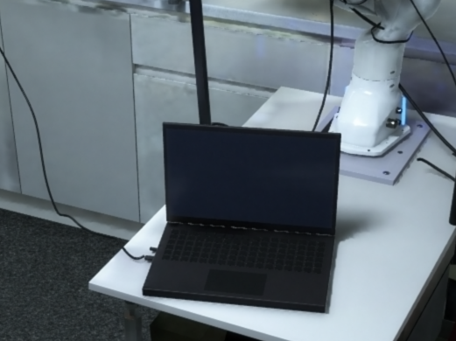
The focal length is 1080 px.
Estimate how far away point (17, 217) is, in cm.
375.9
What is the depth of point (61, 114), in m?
3.371
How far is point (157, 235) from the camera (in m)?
2.281
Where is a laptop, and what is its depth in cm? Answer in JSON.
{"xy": [184, 268], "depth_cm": 214.1}
